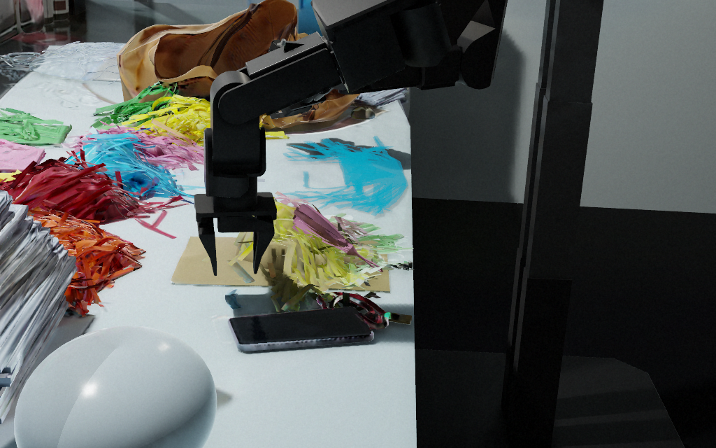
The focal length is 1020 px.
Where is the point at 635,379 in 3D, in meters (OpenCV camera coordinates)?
(0.603, 0.336, 2.219)

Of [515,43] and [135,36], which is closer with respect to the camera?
[135,36]

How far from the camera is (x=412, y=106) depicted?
12.671 feet

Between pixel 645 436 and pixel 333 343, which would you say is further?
pixel 645 436

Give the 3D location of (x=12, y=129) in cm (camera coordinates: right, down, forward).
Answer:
(-66.8, -18.3, 197.4)

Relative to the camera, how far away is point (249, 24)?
7.318 ft

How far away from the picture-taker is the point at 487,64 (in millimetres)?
1921

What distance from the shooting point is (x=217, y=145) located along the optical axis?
1.252 meters

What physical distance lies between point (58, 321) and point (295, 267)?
0.338 m

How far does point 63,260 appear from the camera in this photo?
1.262 m

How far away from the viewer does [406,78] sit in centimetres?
186.2

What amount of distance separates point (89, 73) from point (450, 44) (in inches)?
56.30

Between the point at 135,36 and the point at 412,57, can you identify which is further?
the point at 135,36

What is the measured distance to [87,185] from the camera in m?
1.606

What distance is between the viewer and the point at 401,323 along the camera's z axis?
1307 millimetres

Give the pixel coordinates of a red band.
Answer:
(362, 303)

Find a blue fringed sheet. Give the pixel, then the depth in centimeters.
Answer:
(387, 170), 188.7 centimeters

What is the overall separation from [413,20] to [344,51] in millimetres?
90

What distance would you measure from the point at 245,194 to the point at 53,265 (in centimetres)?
24.8
